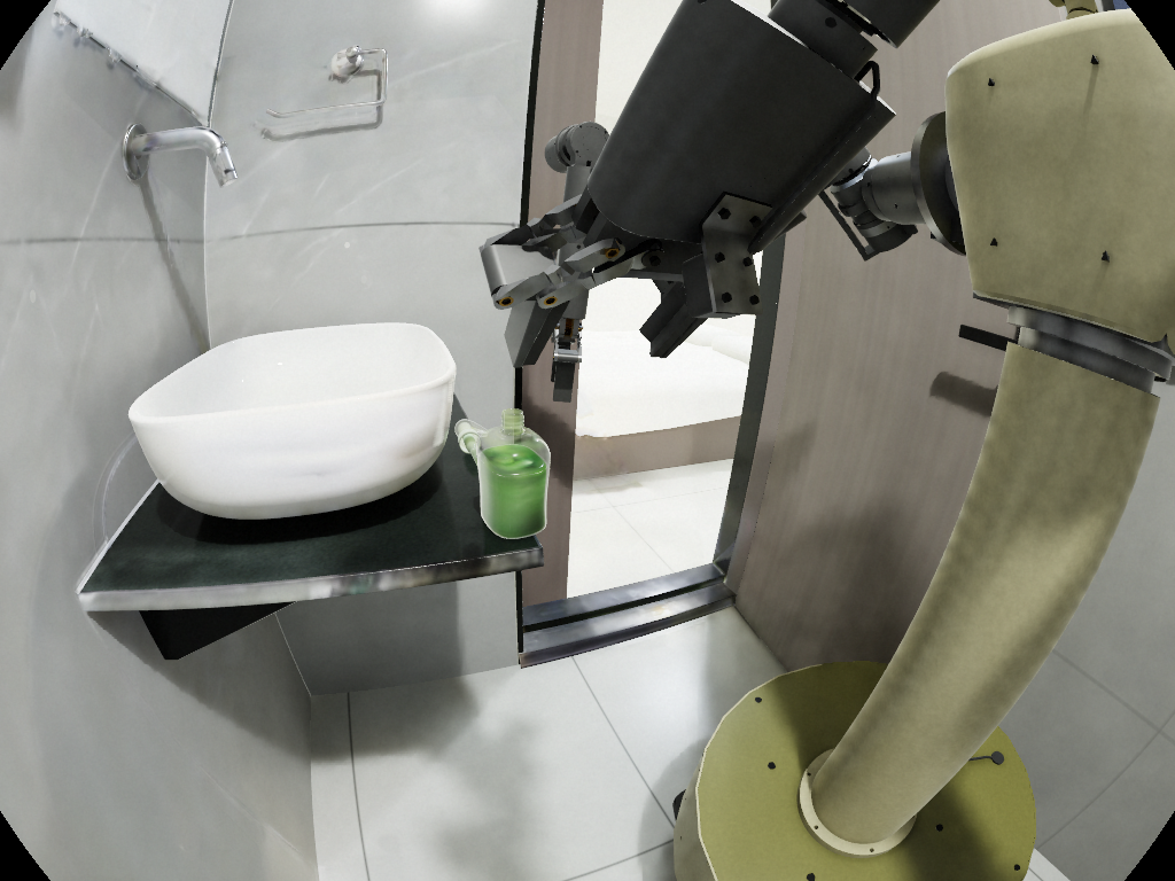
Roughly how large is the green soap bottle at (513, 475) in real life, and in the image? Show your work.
True size ≈ 11.2 cm
Edge pixels: (513, 408), (513, 538)
Size in pixels = 538 - 408 = 130 px
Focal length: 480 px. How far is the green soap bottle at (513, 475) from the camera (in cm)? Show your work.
Distance = focal length · true size / size in pixels = 480 · 11.2 / 130 = 41.4 cm
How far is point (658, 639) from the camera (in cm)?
126.5
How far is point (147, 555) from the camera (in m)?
0.30
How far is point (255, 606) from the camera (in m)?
0.39
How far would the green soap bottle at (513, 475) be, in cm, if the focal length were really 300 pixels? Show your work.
Distance = focal length · true size / size in pixels = 300 · 11.2 / 130 = 25.8 cm
